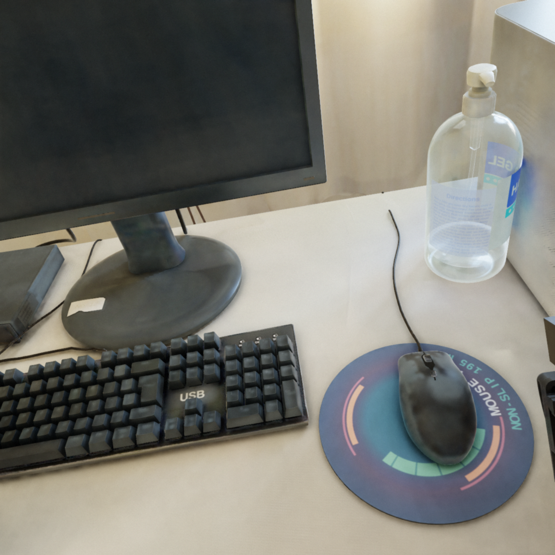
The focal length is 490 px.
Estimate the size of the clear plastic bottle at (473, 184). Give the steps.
Physical span ~ 19.3 cm
Endpoints: (471, 282), (476, 117)
Span in the image = sqrt((476 - 471)**2 + (282 - 117)**2) = 165 px
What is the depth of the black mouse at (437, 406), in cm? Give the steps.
Physical span ~ 10.9 cm
Endpoints: (423, 351), (452, 464)
Span in the image = sqrt((452 - 423)**2 + (464 - 351)**2) = 117 px
Depth = focal length * physical span / span in the image = 490 * 10.9 / 117 = 45.6 cm
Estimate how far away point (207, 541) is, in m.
0.413
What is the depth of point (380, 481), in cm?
42.4
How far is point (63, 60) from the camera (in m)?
0.444
